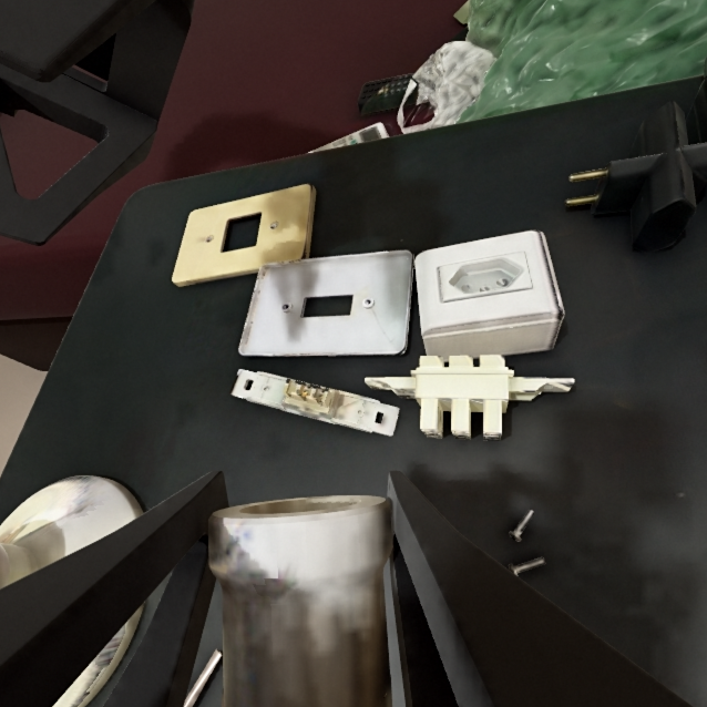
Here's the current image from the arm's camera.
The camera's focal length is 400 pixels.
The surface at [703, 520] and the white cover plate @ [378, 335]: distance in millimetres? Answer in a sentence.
The surface at [703, 520] and the white cover plate @ [378, 335] are 183 mm apart.
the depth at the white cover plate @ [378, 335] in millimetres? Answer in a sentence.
In camera coordinates, the white cover plate @ [378, 335] has a depth of 262 mm.
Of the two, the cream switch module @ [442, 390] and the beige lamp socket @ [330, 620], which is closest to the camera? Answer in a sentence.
When the cream switch module @ [442, 390] and the beige lamp socket @ [330, 620] are compared by distance to the camera, the closer is the beige lamp socket.
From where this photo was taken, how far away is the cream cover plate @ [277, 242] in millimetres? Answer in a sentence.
The cream cover plate @ [277, 242] has a depth from the camera of 324 mm.
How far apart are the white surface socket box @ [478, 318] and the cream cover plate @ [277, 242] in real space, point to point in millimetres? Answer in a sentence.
Measured point to point, the white surface socket box @ [478, 318] and the cream cover plate @ [277, 242] are 185 mm apart.
